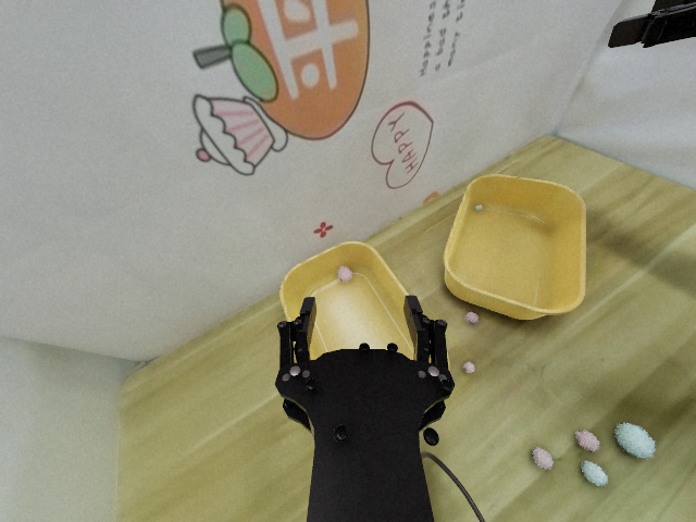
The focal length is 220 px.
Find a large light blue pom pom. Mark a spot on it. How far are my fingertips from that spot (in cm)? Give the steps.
Where the fingertips would meet: pixel (359, 303), depth ≈ 18.1 cm
Large light blue pom pom: pixel (631, 433), depth ≈ 23.4 cm
Ahead = object depth - fingertip depth = 23.4 - 18.1 = 5.3 cm
Right of the fingertips ≈ 28.6 cm
Down from the fingertips ≈ 14.6 cm
Straight-line distance = sqrt(ahead^2 + right^2 + down^2) = sqrt(5.3^2 + 28.6^2 + 14.6^2) = 32.5 cm
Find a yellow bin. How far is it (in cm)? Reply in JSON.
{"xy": [495, 272], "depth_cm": 37.2}
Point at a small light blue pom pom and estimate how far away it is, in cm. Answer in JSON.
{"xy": [596, 474], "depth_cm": 22.6}
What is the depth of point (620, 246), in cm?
36.5
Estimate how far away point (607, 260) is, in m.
0.36
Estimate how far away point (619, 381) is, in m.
0.27
